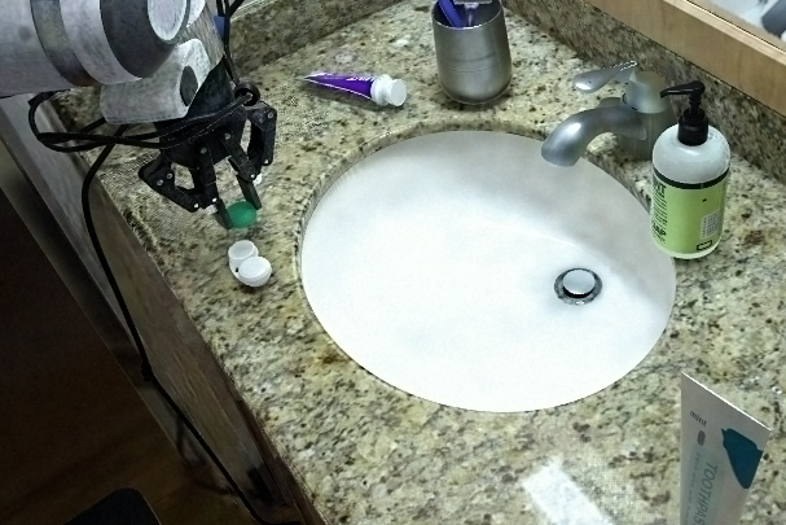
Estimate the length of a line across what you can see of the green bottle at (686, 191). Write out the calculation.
True size: about 6.6 cm
Edges: (651, 190), (726, 193)
Size in the image = sqrt((726 - 651)^2 + (193 - 190)^2) = 75 px
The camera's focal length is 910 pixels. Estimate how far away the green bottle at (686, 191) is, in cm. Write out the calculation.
Depth = focal length * true size / size in the image = 910 * 6.6 / 75 = 80.1 cm
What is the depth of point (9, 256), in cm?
230.4
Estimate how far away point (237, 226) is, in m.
0.891
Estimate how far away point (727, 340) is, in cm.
79.3
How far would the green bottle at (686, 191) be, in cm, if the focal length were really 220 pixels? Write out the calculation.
Depth = focal length * true size / size in the image = 220 * 6.6 / 75 = 19.4 cm
